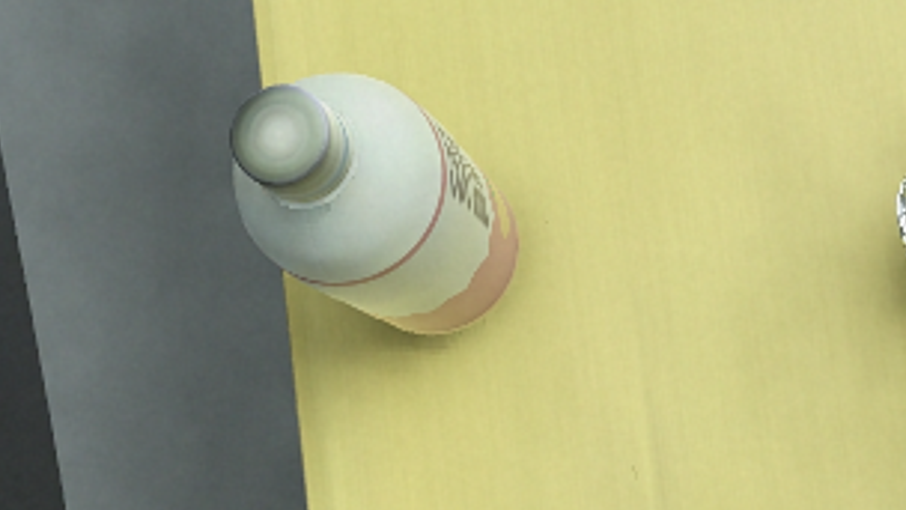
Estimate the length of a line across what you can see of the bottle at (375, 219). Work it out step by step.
True span ≈ 6.3 cm
Opposite edges: (325, 292), (442, 125)
Span in the image = √((442 − 325)² + (292 − 125)²) = 204 px
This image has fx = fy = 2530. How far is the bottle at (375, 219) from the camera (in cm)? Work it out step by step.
Distance = focal length × true span ÷ span in the image = 2530 × 6.3 ÷ 204 = 78.1 cm
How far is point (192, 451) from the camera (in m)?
1.675
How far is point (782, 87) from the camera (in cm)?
88.8
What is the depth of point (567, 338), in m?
0.890
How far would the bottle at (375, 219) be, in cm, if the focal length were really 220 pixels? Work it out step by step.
Distance = focal length × true span ÷ span in the image = 220 × 6.3 ÷ 204 = 6.8 cm
